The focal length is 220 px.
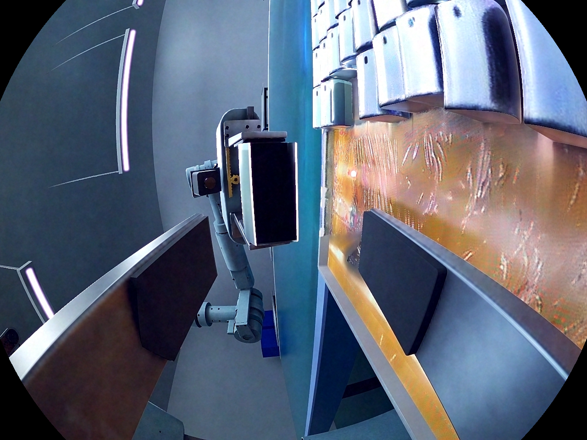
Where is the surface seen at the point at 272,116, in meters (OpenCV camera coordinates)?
(-0.148, -0.736, 1.429)

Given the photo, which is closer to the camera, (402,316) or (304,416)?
(402,316)

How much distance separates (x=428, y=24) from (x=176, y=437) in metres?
0.675

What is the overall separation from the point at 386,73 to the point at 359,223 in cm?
18.6

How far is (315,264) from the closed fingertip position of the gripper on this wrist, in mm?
466

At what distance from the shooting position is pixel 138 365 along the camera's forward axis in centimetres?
3.3

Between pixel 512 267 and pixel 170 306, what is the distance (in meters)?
0.155

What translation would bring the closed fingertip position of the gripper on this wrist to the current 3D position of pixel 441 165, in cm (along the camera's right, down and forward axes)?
(10.9, -5.0, 3.8)

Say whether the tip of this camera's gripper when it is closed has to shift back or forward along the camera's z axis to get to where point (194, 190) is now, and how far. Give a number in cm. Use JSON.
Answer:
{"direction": "forward", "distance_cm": 12.0}

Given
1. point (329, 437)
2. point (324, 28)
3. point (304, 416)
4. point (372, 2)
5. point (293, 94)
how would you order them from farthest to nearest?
1. point (304, 416)
2. point (293, 94)
3. point (329, 437)
4. point (324, 28)
5. point (372, 2)

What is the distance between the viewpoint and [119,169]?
1.246 metres

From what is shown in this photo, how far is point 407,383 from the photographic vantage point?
155 millimetres

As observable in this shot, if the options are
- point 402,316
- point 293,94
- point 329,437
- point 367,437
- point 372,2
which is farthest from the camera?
point 293,94

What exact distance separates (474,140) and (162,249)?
16.4 cm

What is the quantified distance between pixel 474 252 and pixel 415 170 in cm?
8.3

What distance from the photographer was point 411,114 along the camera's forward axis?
0.151 meters

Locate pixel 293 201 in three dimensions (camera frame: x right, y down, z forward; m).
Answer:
(0.000, -0.012, 0.142)

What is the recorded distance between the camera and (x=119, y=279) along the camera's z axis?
3.4 centimetres

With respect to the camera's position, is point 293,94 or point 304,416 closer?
point 293,94

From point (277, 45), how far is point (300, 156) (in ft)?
3.043

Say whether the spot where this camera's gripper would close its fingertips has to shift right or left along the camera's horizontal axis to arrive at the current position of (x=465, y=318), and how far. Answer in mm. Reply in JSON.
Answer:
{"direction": "right", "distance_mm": 36}

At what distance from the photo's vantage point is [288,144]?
0.149 m

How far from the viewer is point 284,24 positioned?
73.3cm

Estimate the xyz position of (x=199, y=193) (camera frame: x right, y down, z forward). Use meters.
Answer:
(-0.094, -0.026, 0.203)

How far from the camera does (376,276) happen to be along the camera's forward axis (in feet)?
0.240

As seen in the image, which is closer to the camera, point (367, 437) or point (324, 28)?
point (324, 28)

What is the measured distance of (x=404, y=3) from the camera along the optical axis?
84 millimetres
